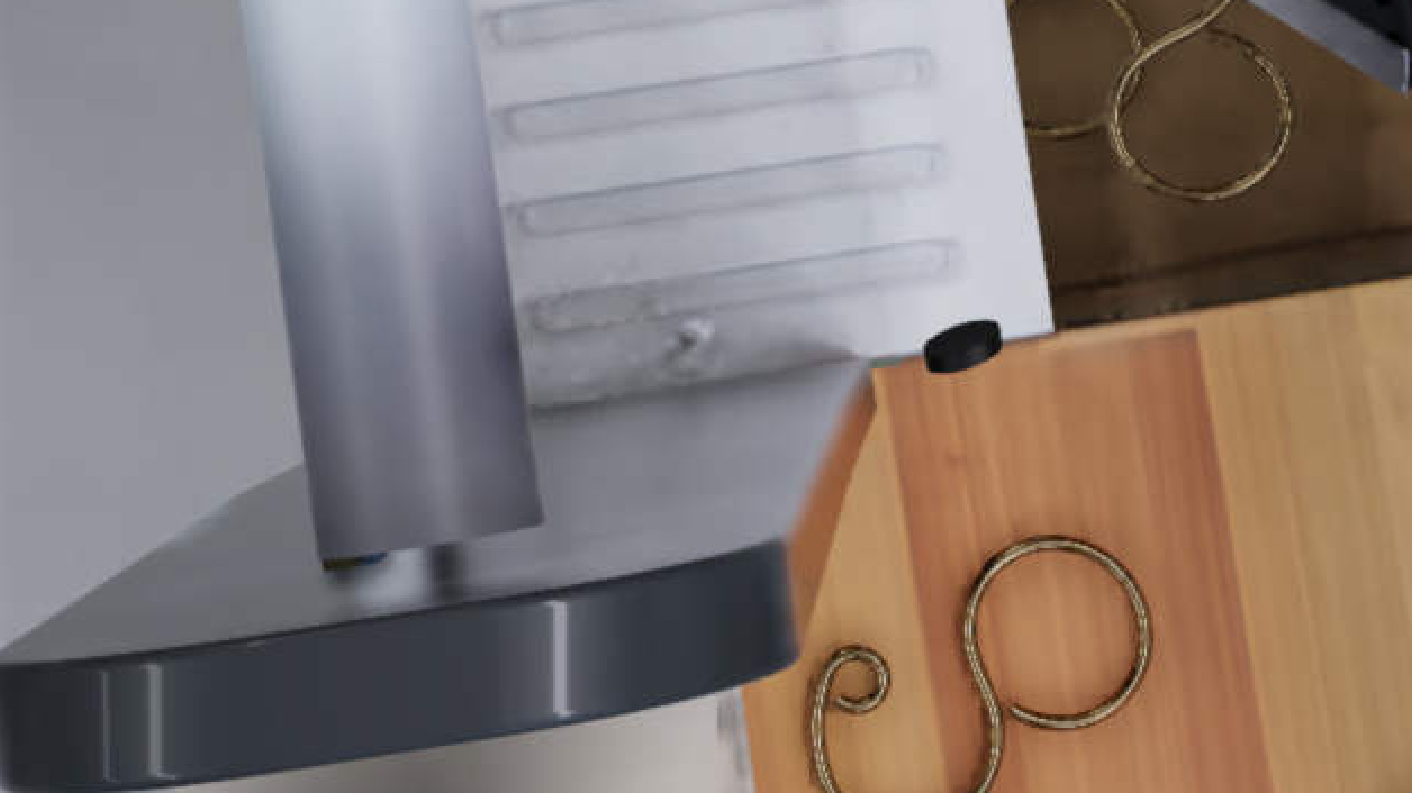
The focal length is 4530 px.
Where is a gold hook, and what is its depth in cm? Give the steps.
Position in the image: (1264, 57)
Edges: (1124, 168), (1275, 63)
Size in pixels = sqrt((1275 - 1124)^2 + (168 - 63)^2) = 184 px
True size: about 3.6 cm
Depth = focal length * true size / size in pixels = 4530 * 3.6 / 184 = 88.6 cm
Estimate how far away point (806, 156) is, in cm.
85.7
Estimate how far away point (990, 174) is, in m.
0.860
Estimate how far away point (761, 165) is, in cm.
85.6
